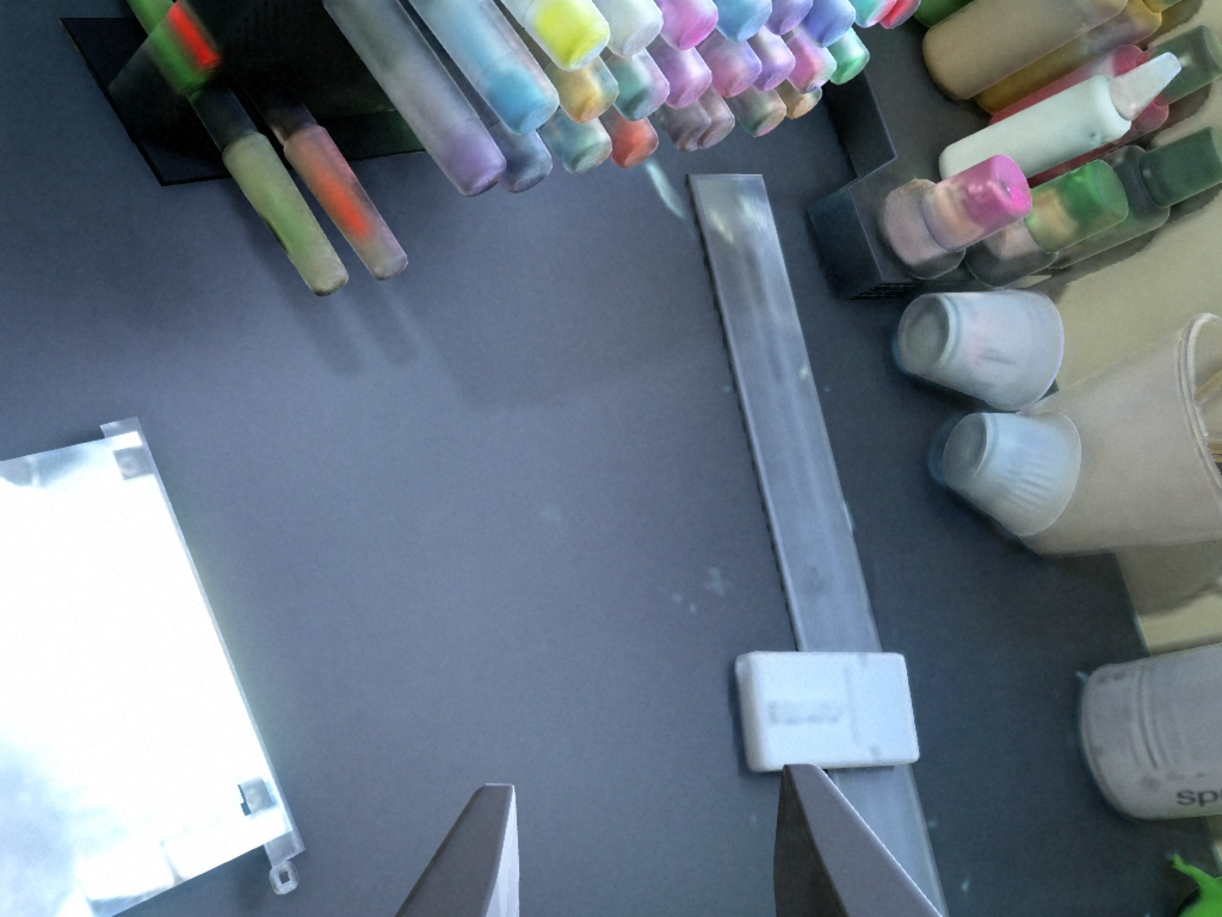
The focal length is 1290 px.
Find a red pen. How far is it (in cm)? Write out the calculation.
Position in the image: (291, 128)
Endpoints: (260, 72), (392, 278)
Size in the image = sqrt((392 - 260)^2 + (278 - 72)^2) = 245 px
True size: about 5.9 cm
Depth = focal length * true size / size in the image = 1290 * 5.9 / 245 = 31.1 cm
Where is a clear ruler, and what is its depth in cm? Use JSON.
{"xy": [821, 564], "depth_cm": 44.2}
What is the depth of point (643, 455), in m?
0.402
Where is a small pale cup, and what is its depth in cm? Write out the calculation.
Position in the image: (1022, 488)
Endpoints: (942, 474), (1078, 474)
Size in the image = 1078 - 942 = 136 px
True size: about 5.1 cm
Depth = focal length * true size / size in the image = 1290 * 5.1 / 136 = 48.4 cm
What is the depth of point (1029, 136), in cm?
51.2
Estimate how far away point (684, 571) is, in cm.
39.9
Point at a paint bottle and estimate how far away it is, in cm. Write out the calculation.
Position in the image: (946, 226)
Endpoints: (888, 247), (1025, 178)
Size in the image = sqrt((1025 - 888)^2 + (247 - 178)^2) = 153 px
True size: about 5.5 cm
Depth = focal length * true size / size in the image = 1290 * 5.5 / 153 = 46.4 cm
